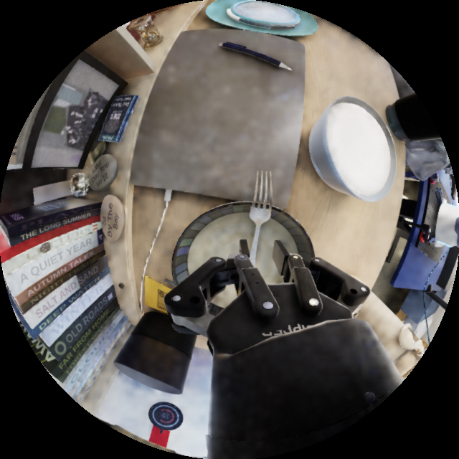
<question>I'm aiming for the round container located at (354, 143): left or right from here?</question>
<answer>right</answer>
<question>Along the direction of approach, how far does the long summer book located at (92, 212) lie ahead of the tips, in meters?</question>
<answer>0.049 meters</answer>
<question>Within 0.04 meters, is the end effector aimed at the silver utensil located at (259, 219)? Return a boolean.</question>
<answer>true</answer>
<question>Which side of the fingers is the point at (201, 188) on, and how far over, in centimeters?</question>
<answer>left 7.5 centimeters</answer>
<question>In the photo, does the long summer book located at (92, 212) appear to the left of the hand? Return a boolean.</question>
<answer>true</answer>
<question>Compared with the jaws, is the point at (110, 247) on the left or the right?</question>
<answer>left</answer>
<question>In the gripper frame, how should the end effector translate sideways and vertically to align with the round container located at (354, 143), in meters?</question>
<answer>right 0.131 meters / up 0.134 meters</answer>
